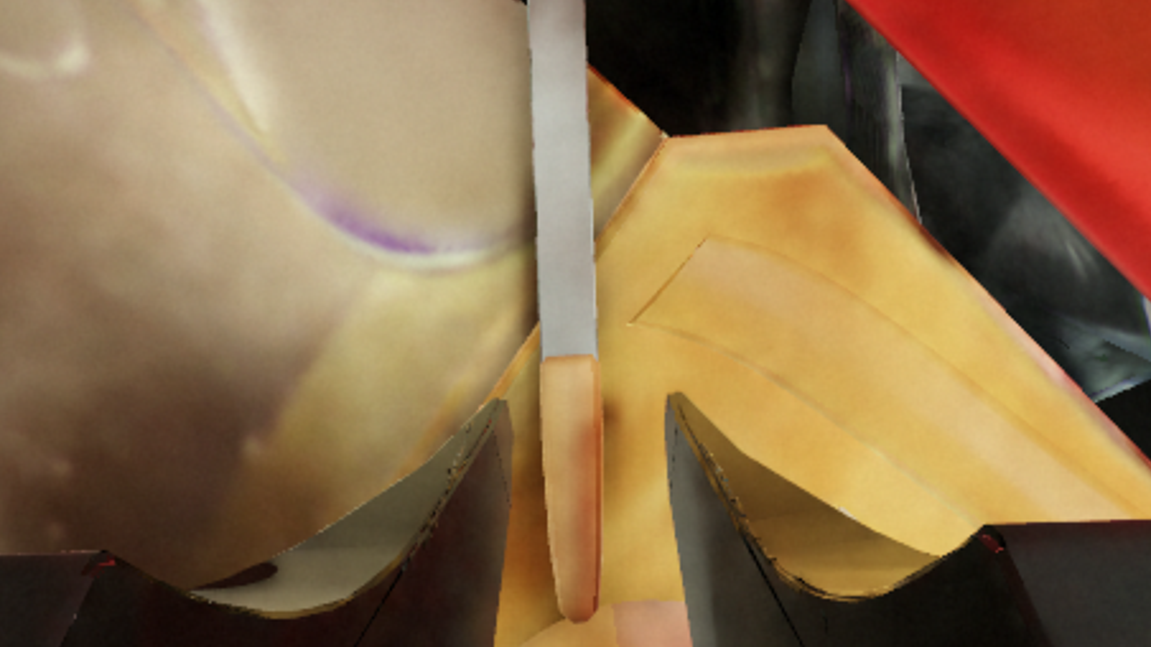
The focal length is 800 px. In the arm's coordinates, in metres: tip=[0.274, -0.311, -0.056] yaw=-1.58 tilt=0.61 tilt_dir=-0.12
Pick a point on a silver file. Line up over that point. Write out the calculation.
Silver file: pixel (581, 373)
Where the gripper would land: (578, 353)
Gap right in the picture ~ 0.000 m
Gap up in the picture ~ -0.003 m
Picture right, in the arm's axes = (cos(yaw), sin(yaw)) = (cos(-1.58), sin(-1.58)) = (-0.009, -1.000)
Picture up, in the arm's axes = (-sin(yaw), cos(yaw)) = (1.000, -0.009)
Move = gap right * picture right + gap up * picture up = 0.000 * (-0.009, -1.000) + (-0.003) * (1.000, -0.009) = (-0.003, 0.000) m
Goal = tip + move = (0.274, -0.311) + (-0.003, 0.000) = (0.271, -0.311) m
Length of the move = sqrt((-0.003)**2 + 0.000**2) = 0.003 m
Lined up before the move (within 0.02 m)? 0.003 < 0.02, so yes
